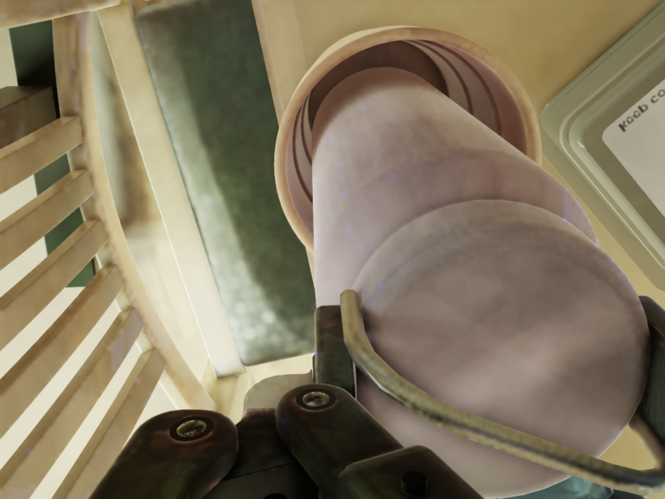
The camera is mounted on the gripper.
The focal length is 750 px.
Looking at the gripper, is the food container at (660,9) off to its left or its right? right
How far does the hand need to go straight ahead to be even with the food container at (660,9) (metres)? 0.223
